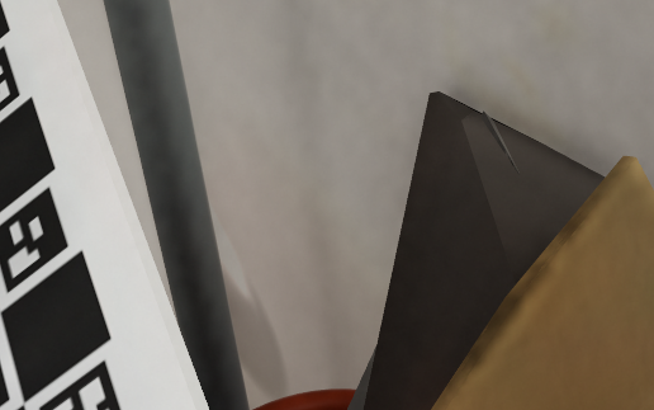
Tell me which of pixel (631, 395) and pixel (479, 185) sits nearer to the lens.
pixel (631, 395)
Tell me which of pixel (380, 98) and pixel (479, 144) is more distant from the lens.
pixel (380, 98)
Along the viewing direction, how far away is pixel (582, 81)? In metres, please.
0.305
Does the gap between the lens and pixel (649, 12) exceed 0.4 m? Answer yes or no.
no
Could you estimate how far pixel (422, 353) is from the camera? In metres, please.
0.220
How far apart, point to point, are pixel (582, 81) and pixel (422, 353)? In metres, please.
0.114
